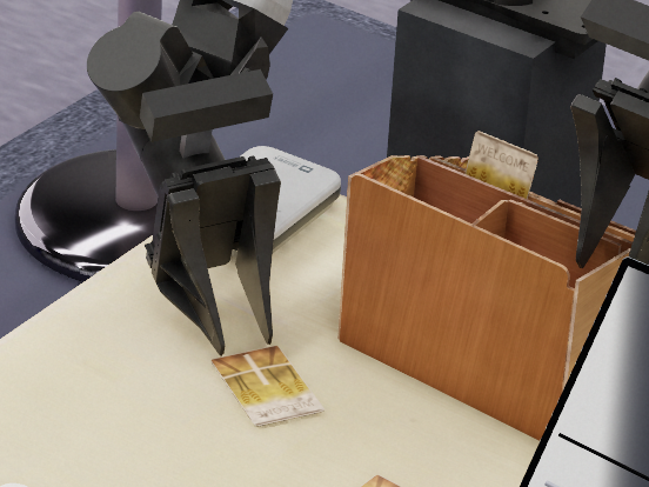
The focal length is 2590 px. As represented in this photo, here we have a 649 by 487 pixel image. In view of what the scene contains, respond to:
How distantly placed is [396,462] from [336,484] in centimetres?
4.9

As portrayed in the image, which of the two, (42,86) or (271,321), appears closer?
(271,321)

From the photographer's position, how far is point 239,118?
1.844m

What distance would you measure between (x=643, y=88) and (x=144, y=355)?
1.386 feet

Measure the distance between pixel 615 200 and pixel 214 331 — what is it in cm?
30.5

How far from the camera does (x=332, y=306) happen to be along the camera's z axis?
6.388ft

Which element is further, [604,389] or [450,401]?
[450,401]

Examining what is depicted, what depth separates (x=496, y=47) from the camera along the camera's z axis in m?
2.259

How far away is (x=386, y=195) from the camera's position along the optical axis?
181.6 centimetres

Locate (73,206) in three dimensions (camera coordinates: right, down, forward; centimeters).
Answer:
(-32.9, -4.8, 338.5)

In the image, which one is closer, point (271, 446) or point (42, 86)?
point (271, 446)

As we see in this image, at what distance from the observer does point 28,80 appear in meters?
3.733

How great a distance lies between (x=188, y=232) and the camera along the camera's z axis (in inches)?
72.49

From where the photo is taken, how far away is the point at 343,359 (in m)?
1.890

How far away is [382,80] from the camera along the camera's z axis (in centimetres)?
377.8

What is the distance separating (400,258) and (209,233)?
0.149m

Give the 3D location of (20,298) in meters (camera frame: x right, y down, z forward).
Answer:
(-0.383, 0.069, 3.258)
